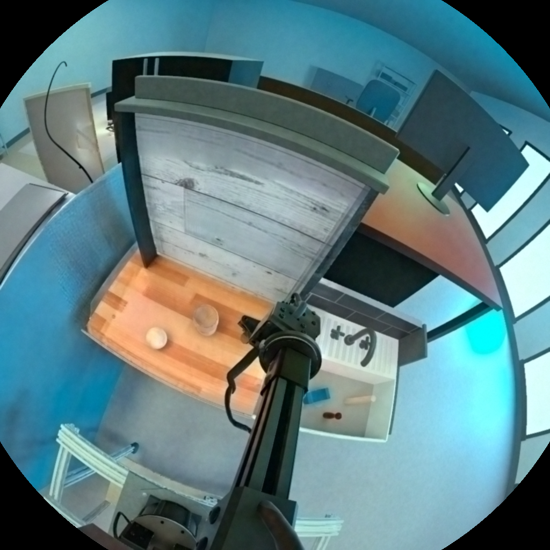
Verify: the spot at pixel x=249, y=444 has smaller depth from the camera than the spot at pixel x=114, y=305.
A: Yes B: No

A: Yes

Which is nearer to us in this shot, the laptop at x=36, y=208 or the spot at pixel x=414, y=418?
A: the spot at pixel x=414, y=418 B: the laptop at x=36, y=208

B: the laptop at x=36, y=208

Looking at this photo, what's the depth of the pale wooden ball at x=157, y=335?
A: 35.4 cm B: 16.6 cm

A: 35.4 cm

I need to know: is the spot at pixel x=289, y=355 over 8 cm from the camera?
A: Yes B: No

A: Yes

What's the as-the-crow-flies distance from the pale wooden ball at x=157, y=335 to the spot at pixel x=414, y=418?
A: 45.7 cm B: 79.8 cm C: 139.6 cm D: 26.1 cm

C: 139.6 cm

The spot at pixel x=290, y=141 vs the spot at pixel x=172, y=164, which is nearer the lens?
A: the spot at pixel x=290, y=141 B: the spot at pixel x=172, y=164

A: the spot at pixel x=290, y=141

